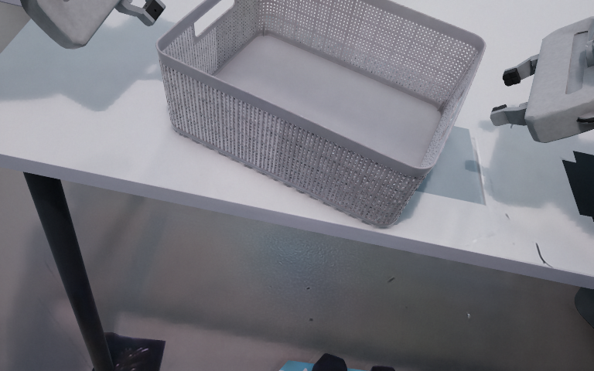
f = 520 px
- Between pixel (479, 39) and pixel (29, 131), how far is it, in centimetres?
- The distance is about 58.8 cm.
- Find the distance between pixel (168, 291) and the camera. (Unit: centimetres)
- Approximately 135.4 cm.
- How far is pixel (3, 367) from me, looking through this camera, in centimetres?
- It's 116.9 cm away.
